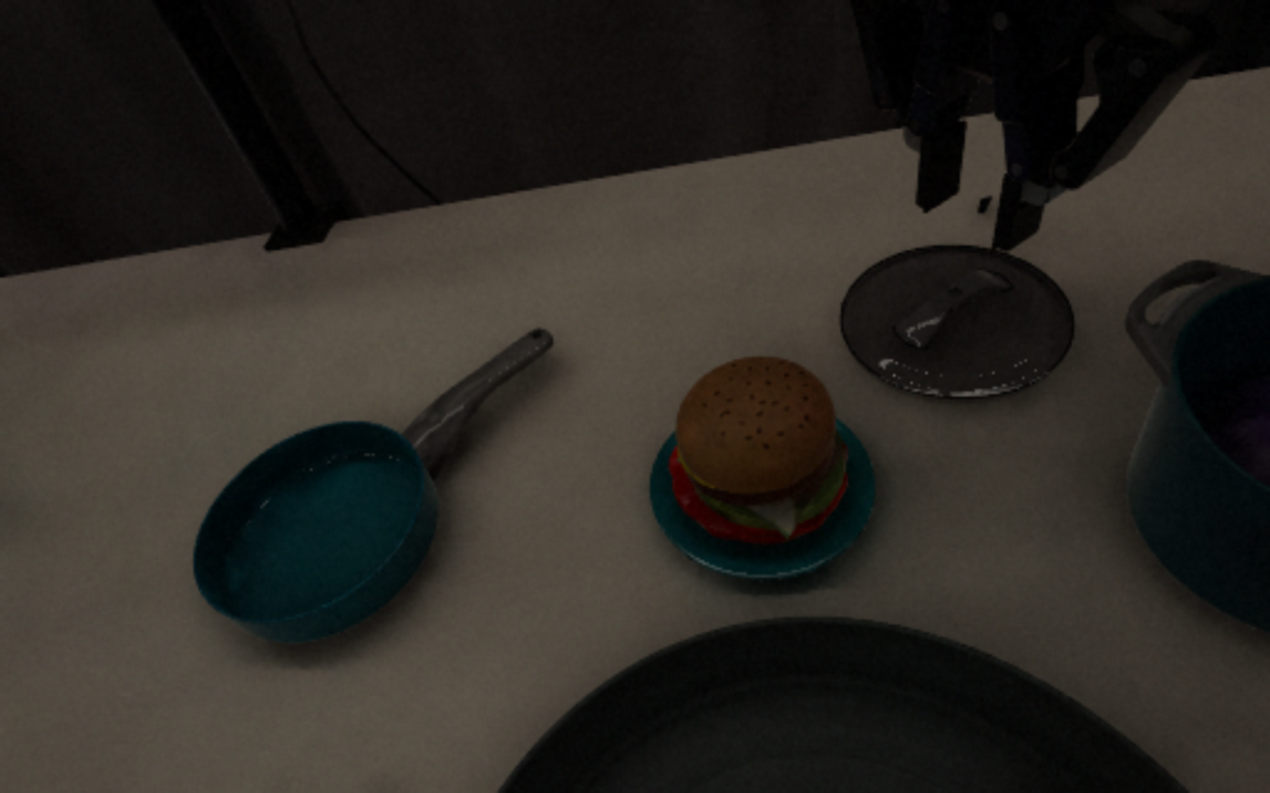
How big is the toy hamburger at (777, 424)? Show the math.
Physical size ≈ 6.5 cm
Opposite edges: (674, 424), (835, 424)
Size in the image = 835 − 674 = 161 px
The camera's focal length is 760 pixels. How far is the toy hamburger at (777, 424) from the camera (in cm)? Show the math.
Distance = focal length × physical size ÷ size in the image = 760 × 6.5 ÷ 161 = 30.7 cm
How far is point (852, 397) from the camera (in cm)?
38.1
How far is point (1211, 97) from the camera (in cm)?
47.3
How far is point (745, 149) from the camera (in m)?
1.123
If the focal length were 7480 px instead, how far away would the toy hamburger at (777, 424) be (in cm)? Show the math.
Distance = focal length × physical size ÷ size in the image = 7480 × 6.5 ÷ 161 = 302.0 cm
